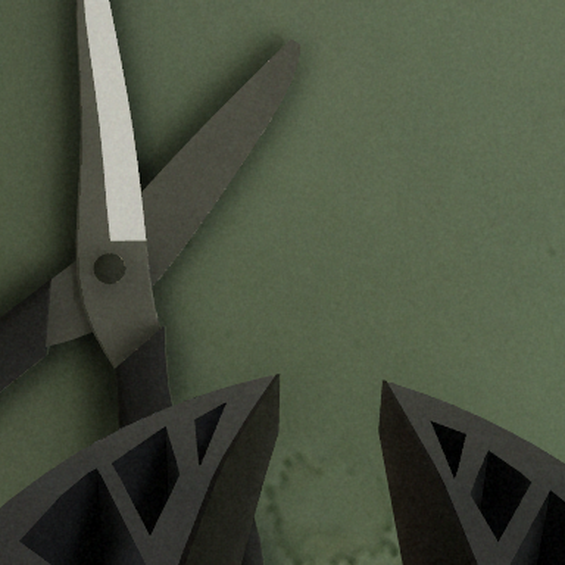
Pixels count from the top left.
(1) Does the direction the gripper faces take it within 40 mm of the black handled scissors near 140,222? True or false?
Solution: False.
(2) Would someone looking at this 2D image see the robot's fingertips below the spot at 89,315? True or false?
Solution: True.
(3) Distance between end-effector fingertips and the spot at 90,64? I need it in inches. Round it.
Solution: 5 in.
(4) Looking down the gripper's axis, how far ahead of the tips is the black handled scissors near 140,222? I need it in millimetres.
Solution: 70 mm.
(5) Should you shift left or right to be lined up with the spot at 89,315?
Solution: Left.
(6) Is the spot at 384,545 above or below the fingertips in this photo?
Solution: Below.
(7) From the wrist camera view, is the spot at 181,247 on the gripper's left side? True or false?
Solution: True.
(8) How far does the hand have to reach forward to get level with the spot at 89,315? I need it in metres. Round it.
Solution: 0.06 m.
